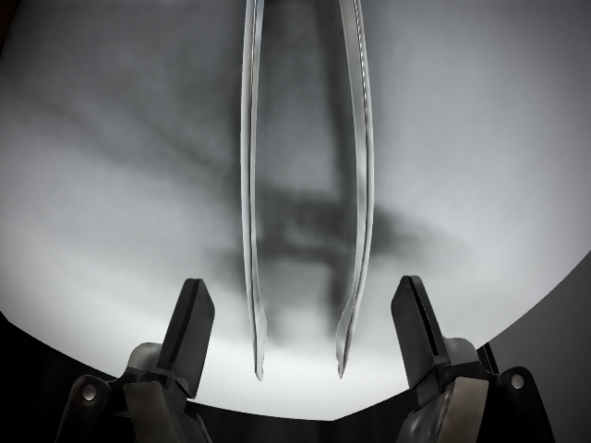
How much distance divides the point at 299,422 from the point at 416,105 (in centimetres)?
70.6

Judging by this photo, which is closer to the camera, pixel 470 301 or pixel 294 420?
pixel 470 301

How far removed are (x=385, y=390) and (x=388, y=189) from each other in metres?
0.299

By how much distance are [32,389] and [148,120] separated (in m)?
0.679

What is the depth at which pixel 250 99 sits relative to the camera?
2.53 inches

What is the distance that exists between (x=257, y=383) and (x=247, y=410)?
15.8 cm

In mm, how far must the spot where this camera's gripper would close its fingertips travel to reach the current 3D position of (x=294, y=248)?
28

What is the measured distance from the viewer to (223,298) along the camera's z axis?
0.521 ft

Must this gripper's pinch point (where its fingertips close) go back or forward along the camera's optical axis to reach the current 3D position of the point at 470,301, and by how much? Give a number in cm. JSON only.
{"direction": "forward", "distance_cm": 5.9}

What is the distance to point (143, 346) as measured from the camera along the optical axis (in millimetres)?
72

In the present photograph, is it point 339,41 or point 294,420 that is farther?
point 294,420

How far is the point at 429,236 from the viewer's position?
0.414ft

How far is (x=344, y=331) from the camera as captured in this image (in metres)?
0.162

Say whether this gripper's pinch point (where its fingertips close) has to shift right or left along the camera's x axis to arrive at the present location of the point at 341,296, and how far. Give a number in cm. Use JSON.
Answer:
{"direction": "right", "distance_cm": 2.3}

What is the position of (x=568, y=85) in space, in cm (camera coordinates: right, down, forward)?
(12.5, -6.2, 7.0)

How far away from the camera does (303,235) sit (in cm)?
12.6

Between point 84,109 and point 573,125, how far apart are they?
0.228 meters

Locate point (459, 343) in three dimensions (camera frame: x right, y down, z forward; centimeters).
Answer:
(5.3, 3.9, 7.2)

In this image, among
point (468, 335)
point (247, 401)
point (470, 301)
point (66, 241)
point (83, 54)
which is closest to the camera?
point (83, 54)

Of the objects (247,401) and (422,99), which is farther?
(247,401)

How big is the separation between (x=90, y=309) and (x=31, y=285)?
7.8cm

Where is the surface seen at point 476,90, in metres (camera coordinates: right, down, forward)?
(0.069, -0.050, 0.081)

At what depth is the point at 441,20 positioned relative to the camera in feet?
0.218

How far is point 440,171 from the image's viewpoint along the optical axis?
10.3cm

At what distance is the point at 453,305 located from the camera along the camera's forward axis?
0.167 metres

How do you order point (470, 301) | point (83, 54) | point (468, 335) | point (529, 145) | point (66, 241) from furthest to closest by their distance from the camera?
point (468, 335), point (470, 301), point (66, 241), point (529, 145), point (83, 54)

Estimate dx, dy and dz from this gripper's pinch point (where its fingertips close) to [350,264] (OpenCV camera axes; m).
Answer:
(0.025, -0.001, 0.032)
